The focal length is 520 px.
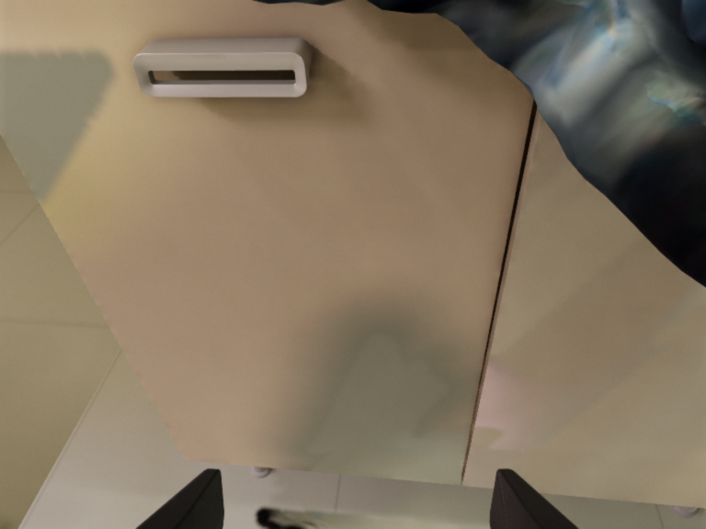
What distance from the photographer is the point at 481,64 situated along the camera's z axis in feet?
1.057

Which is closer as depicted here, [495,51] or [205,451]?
[495,51]

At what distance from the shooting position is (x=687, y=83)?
186 mm

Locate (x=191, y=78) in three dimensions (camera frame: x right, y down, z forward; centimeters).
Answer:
(-11.0, -12.6, 35.1)

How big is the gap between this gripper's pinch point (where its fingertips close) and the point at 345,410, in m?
0.521

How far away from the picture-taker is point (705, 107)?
0.184m

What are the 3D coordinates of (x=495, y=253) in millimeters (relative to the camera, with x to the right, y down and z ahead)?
(117, -9, 424)

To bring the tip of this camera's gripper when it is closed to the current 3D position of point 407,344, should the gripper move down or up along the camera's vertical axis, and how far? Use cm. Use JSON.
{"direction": "down", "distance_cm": 3.3}

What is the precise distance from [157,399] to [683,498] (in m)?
0.676

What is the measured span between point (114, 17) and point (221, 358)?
13.99 inches

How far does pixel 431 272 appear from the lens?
44.6cm

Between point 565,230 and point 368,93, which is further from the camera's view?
point 565,230

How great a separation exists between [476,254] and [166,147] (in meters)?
0.258

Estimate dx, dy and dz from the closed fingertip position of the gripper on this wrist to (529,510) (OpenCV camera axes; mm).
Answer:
(28, -7, -22)

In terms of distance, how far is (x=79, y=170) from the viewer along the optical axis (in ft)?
1.364

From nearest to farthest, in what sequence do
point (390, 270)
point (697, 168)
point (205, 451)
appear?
point (697, 168), point (390, 270), point (205, 451)

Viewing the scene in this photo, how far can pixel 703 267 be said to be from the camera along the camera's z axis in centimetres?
20.8

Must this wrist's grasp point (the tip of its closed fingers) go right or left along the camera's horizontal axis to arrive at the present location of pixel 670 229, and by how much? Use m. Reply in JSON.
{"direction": "right", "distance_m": 0.127}

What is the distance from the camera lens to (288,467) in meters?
0.731

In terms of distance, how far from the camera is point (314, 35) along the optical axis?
0.322 metres

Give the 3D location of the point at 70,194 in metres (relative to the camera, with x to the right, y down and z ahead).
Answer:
(-0.237, -0.059, 0.434)

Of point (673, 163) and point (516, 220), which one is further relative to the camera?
point (516, 220)

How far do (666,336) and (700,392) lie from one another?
0.330 feet

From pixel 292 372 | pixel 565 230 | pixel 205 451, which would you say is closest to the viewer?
pixel 565 230

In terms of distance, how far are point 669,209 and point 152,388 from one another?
58.9cm

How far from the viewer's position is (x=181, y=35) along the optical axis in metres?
0.332

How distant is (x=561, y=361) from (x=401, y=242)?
0.670 feet
